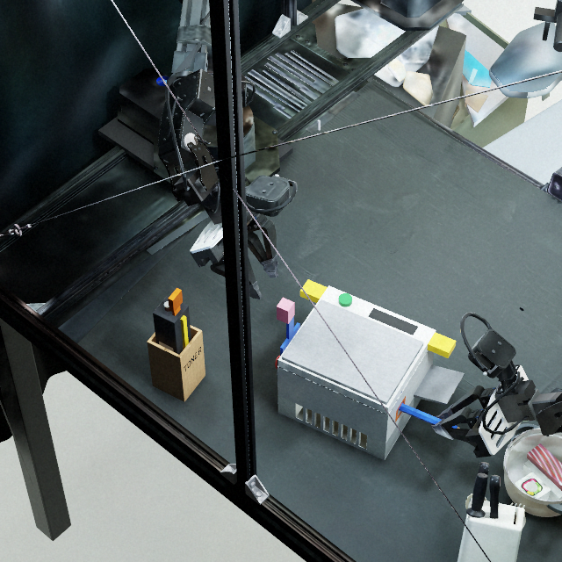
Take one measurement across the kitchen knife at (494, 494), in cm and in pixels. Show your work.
Actual size ≈ 5.6 cm
Edge pixels: (494, 475), (494, 518)
Size in pixels = 518 - 475 = 43 px
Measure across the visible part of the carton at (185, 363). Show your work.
Actual size ≈ 7.9 cm
Edge pixels: (150, 368), (204, 361)
Size in pixels = √((204 - 150)² + (368 - 361)²) = 54 px
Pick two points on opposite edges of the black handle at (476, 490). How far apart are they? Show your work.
Actual size ≈ 5.7 cm
Edge pixels: (475, 517), (478, 473)
Size in pixels = √((478 - 475)² + (517 - 473)²) = 44 px
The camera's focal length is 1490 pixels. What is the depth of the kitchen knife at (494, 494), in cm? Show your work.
Depth = focal length · actual size / size in pixels = 1490 · 5.6 / 43 = 194.0 cm
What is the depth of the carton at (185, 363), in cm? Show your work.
Depth = focal length · actual size / size in pixels = 1490 · 7.9 / 54 = 218.0 cm
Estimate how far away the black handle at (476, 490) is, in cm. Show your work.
Depth = focal length · actual size / size in pixels = 1490 · 5.7 / 44 = 193.0 cm
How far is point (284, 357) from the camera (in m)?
2.035
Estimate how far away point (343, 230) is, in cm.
236.3
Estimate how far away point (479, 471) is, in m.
1.895
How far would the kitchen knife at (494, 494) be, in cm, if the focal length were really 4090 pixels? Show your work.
Depth = focal length · actual size / size in pixels = 4090 · 5.6 / 43 = 532.7 cm
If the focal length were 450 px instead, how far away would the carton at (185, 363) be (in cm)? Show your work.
Depth = focal length · actual size / size in pixels = 450 · 7.9 / 54 = 65.8 cm
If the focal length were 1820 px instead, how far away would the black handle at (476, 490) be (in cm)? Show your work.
Depth = focal length · actual size / size in pixels = 1820 · 5.7 / 44 = 235.8 cm
